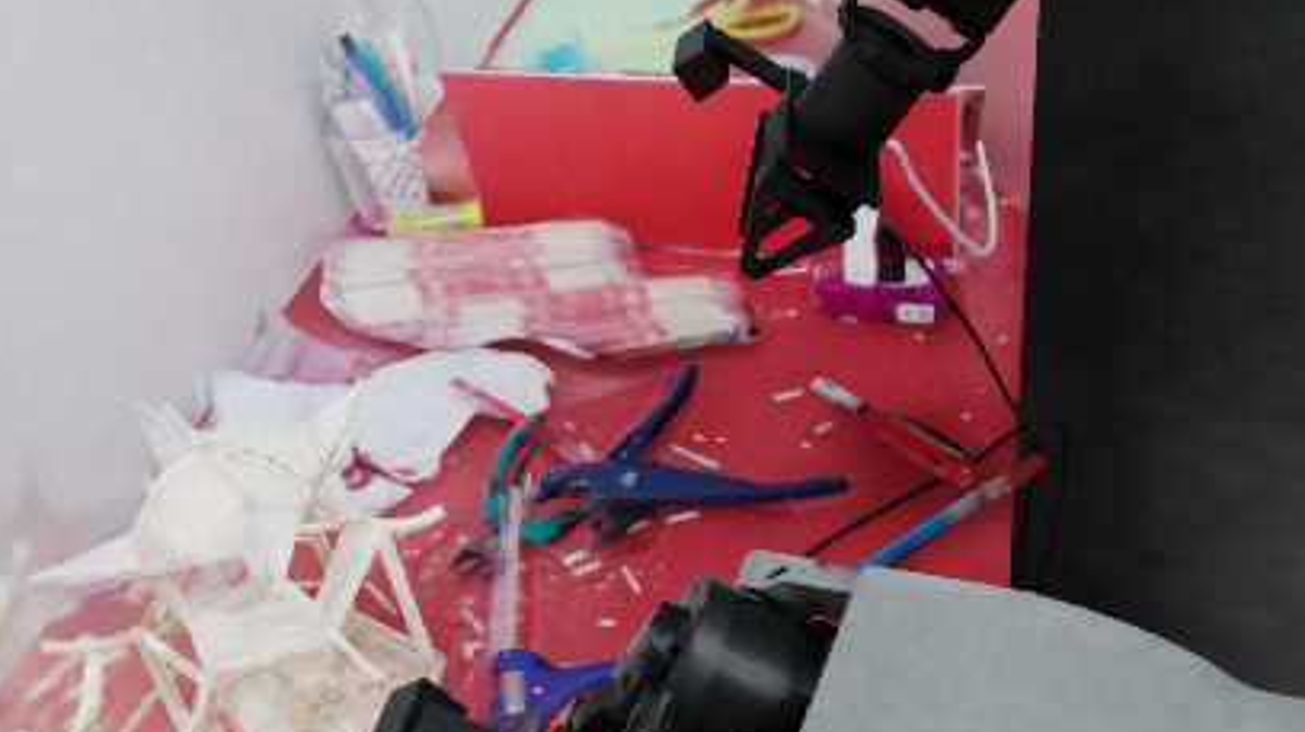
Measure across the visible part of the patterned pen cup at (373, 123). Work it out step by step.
True size ≈ 14.3 cm
Opposite edges: (359, 38), (388, 214)
Size in the image = √((388 − 359)² + (214 − 38)²) = 178 px
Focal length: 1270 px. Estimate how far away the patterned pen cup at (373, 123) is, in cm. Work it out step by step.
Distance = focal length × true size / size in the image = 1270 × 14.3 / 178 = 102.0 cm
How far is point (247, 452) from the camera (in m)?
0.60
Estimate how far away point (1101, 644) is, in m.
0.35
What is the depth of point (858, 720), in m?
0.38
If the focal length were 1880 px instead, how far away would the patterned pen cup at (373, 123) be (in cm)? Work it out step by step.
Distance = focal length × true size / size in the image = 1880 × 14.3 / 178 = 151.0 cm
